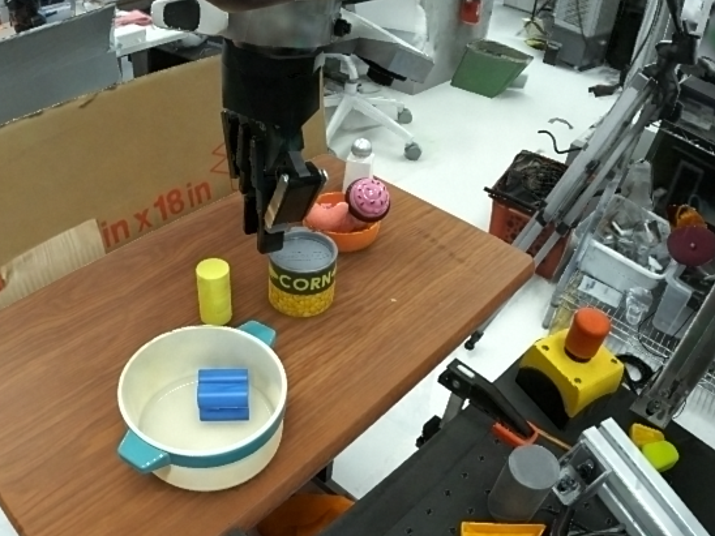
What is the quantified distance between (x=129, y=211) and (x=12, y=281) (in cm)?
16.1

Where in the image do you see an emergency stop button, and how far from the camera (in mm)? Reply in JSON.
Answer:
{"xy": [581, 368], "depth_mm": 543}

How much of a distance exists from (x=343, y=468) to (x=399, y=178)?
4.460ft

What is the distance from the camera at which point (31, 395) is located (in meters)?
0.462

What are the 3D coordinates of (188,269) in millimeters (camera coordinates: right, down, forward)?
(-178, 1, 618)

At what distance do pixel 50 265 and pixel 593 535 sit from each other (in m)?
0.595

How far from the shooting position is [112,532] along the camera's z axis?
1.234ft

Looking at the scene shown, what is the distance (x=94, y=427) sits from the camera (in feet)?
1.466

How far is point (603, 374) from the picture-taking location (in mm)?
538

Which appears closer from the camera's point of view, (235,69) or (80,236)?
(235,69)

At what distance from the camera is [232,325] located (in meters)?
0.559

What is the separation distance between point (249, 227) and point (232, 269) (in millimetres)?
121

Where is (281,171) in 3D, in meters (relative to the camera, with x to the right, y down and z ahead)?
(-0.053, -0.068, 0.417)

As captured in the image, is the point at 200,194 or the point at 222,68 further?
the point at 200,194

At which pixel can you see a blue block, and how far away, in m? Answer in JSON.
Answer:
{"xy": [226, 387], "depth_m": 0.449}

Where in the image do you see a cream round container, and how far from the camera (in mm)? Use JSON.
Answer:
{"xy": [187, 447], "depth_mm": 440}

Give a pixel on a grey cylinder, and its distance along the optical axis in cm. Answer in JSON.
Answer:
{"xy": [529, 467], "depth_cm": 42.9}

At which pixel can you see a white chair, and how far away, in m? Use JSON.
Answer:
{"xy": [352, 76], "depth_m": 2.120}

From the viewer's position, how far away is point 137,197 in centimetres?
66.9

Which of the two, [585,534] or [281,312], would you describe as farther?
[281,312]

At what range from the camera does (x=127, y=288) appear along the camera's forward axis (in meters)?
0.584

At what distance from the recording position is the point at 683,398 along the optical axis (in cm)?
54.8
